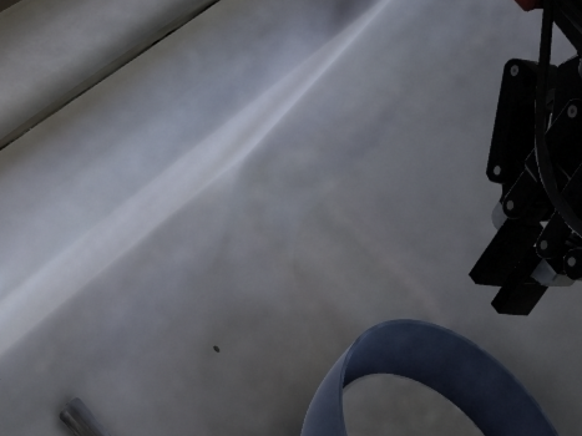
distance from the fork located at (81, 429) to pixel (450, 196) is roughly 0.28 m
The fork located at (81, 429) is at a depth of 1.13 m.
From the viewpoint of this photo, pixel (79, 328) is 1.15 m away.
